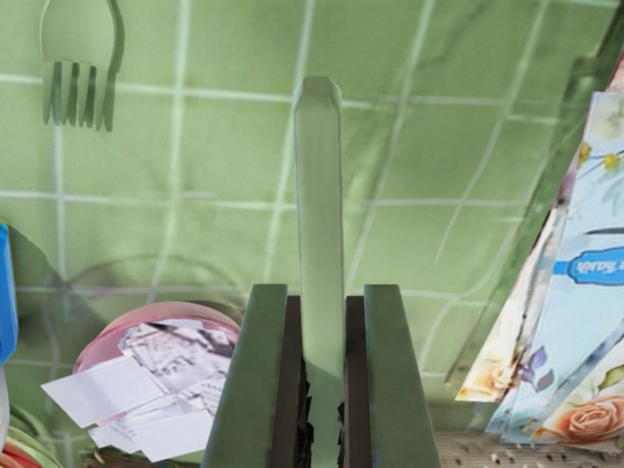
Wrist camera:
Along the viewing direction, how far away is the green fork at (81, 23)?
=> 30.3 centimeters
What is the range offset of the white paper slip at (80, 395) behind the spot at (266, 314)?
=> 28.1 centimeters
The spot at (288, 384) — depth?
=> 8.9 centimeters
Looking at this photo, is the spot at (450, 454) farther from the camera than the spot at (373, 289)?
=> Yes
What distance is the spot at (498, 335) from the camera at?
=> 41.7 centimeters
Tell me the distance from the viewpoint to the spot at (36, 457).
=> 43.9 centimeters
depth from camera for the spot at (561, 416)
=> 43.8 centimeters
